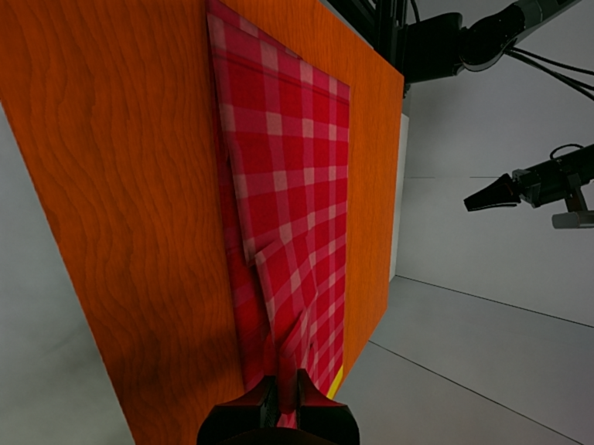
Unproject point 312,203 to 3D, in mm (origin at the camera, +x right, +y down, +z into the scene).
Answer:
(14, -17, 200)

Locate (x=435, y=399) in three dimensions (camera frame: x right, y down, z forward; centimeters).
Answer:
(27.9, 35.7, 44.2)

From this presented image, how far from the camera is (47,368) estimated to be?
0.503 feet

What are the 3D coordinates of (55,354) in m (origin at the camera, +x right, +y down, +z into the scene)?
(-0.172, 0.094, 0.155)

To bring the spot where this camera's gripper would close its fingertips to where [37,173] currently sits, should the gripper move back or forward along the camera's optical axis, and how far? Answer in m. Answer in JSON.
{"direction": "back", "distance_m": 0.072}

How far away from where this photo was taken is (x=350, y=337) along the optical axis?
352 millimetres

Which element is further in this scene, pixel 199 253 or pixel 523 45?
pixel 523 45

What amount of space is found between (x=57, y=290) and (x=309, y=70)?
244 millimetres

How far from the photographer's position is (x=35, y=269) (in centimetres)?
14.3

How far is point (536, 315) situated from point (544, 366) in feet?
0.732

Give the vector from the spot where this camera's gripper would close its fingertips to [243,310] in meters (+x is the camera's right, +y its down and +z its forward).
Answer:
(-0.032, -0.050, 0.007)

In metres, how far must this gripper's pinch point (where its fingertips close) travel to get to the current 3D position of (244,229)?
0.113

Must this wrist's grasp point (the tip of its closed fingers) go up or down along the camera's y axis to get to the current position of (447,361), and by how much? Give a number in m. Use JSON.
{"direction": "down", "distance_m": 0.218}

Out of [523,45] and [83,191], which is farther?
[523,45]

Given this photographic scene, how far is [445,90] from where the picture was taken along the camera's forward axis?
0.686m

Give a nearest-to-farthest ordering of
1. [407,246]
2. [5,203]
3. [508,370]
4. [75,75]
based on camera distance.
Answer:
[75,75] < [5,203] < [508,370] < [407,246]

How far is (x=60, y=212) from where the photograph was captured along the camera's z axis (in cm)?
8.5

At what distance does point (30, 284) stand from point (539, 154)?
968 mm

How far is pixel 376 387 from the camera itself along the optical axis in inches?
18.40

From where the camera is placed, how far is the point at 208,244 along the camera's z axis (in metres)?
0.135

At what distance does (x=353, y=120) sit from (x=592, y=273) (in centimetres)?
82.1

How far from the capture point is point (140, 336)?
11.2 centimetres

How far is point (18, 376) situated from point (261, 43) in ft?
0.873

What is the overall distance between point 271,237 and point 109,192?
9.2cm

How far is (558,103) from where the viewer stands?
55.1 centimetres

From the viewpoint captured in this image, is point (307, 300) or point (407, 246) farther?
point (407, 246)

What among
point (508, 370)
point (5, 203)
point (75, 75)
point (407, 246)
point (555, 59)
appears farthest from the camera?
point (407, 246)
